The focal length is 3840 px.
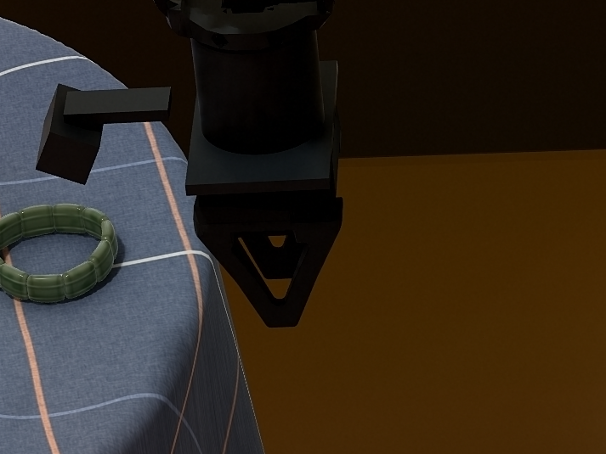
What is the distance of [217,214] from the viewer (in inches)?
68.88

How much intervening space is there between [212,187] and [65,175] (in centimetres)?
7.8

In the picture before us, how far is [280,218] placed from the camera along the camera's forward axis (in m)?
1.749

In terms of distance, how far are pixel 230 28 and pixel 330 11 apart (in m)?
0.046

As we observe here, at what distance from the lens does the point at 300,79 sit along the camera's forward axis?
1734mm

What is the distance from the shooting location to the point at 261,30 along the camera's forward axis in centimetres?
170.9

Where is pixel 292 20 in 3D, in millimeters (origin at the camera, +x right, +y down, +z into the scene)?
(-5, -92, 1714)

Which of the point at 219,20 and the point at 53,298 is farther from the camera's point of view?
the point at 53,298

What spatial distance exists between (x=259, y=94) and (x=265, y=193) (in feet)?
0.179

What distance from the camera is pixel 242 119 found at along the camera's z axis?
5.697 feet

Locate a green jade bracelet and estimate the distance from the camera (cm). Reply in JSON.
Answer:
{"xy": [16, 278], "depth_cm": 194.8}

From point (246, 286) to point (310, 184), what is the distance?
8.3 centimetres

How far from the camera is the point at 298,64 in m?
1.729

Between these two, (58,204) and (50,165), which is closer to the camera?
(50,165)

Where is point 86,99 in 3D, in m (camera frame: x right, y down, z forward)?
(-0.100, -0.059, 1.770)

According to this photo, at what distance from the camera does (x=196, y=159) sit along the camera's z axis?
1747 mm

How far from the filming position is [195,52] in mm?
1737
